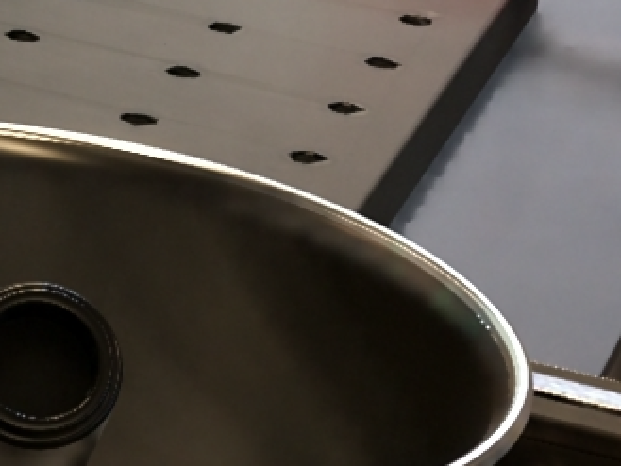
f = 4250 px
From the lens, pixel (74,289) is about 17.2 in away.
From the lens, pixel (489,346) is about 15.8 in away.
In camera coordinates, pixel (95,259) has a depth of 17.1 in.
